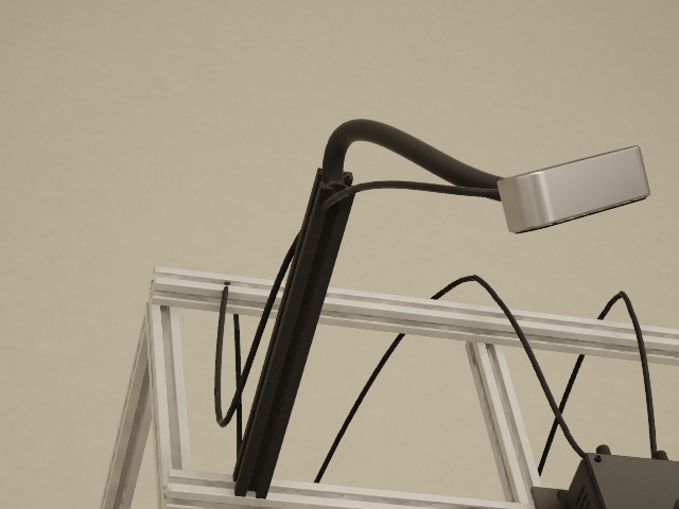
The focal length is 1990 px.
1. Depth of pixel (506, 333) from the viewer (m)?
1.45
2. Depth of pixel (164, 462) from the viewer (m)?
1.26
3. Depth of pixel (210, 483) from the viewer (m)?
1.23
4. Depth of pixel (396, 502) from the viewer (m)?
1.26
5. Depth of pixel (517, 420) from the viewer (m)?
1.39
